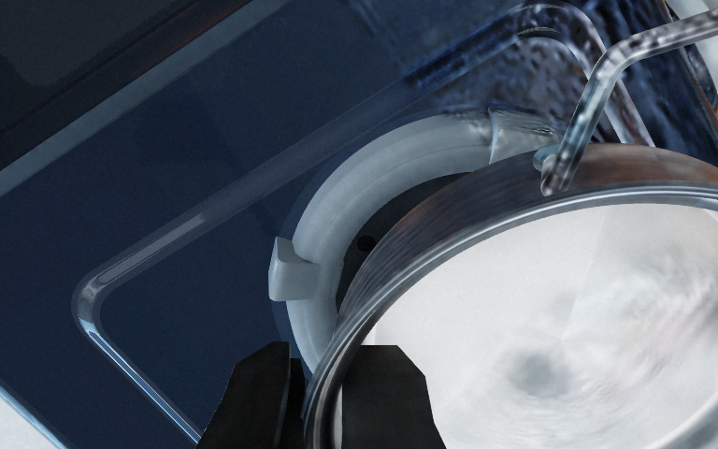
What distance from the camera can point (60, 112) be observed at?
0.596ft

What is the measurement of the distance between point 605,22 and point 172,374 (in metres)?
0.121

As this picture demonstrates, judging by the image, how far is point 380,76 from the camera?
0.168 m

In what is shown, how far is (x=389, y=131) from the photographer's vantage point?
17.0 centimetres

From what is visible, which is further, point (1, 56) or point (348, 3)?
point (1, 56)

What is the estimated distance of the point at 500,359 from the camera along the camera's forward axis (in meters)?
0.168

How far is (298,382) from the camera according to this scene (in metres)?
0.139

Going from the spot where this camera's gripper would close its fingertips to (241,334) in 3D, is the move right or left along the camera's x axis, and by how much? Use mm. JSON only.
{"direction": "left", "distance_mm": 21}

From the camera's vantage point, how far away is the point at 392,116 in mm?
169

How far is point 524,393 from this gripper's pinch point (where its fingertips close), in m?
0.045

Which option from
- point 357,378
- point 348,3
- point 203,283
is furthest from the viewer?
point 203,283

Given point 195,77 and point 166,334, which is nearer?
point 195,77

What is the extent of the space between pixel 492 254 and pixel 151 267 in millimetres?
74

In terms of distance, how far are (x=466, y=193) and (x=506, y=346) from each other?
0.044 meters

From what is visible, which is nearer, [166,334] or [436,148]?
[436,148]

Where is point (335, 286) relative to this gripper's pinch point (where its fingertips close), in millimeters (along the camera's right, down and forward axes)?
(0, -18, 28)

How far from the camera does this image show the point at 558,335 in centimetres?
16.6

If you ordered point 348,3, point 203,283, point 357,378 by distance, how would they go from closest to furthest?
1. point 357,378
2. point 348,3
3. point 203,283

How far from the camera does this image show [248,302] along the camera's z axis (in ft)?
0.615

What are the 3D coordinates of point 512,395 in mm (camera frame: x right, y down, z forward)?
(31, 35, 173)

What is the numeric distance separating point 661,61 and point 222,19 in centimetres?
8.8

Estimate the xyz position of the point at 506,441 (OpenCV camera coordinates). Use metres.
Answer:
(0.031, 0.046, 0.180)

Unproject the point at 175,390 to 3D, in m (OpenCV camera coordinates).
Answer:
(-0.043, 0.039, 0.198)

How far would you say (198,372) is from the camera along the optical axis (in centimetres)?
19.6

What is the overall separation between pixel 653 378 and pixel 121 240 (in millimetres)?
115

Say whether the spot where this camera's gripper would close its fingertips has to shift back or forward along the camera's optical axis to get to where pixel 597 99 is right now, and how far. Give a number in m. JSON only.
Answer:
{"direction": "back", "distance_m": 0.037}

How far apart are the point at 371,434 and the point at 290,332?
0.068m
